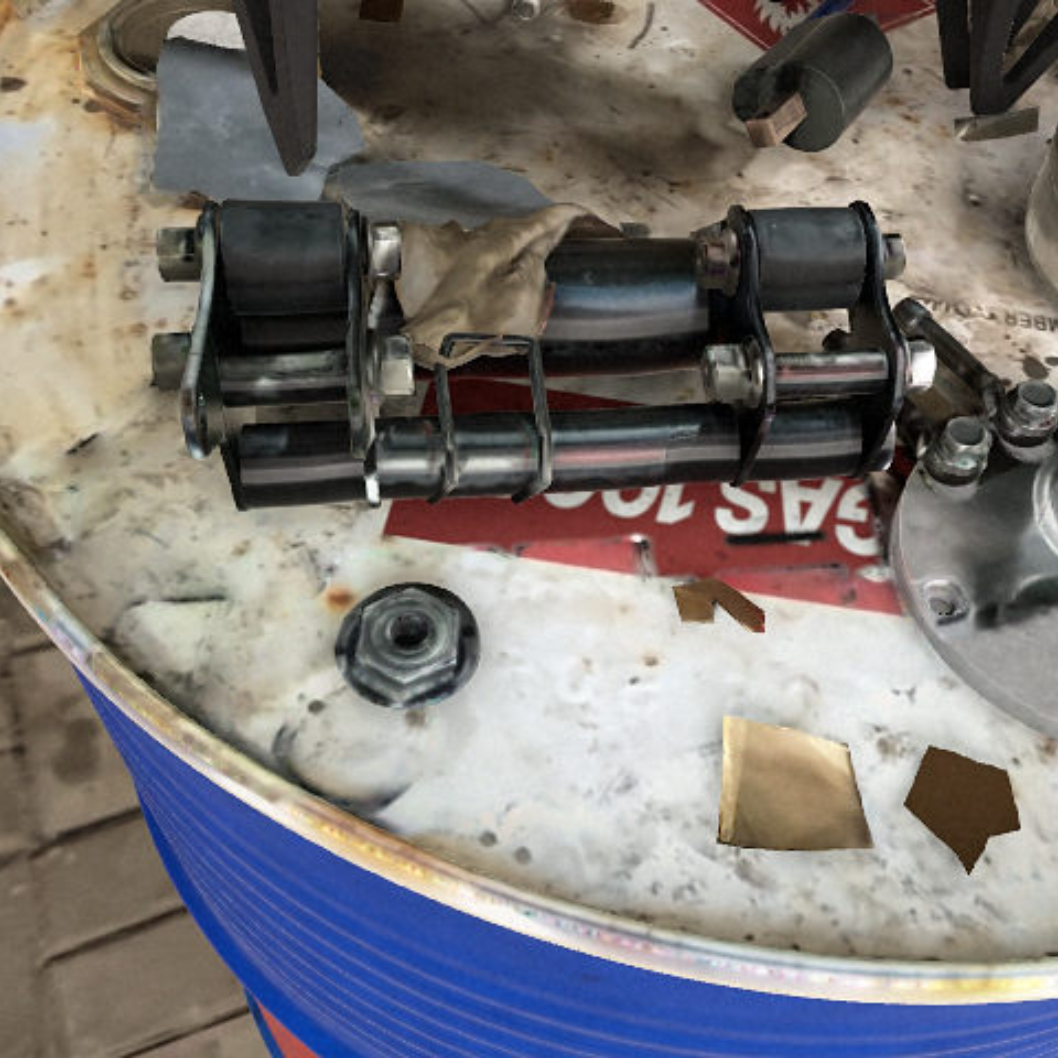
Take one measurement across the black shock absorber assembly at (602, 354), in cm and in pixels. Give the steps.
Physical size ≈ 19.3 cm
Endpoints: (149, 354), (934, 354)
Size in pixels = 934 - 149 = 785 px
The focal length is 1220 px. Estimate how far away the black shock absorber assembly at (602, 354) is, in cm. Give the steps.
Depth = focal length × physical size / size in pixels = 1220 × 19.3 / 785 = 30.0 cm
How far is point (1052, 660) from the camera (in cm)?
32.3
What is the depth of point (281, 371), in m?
0.291
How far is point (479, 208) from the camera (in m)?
0.399
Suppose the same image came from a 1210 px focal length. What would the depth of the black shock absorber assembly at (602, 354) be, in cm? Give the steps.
Depth = focal length × physical size / size in pixels = 1210 × 19.3 / 785 = 29.7 cm
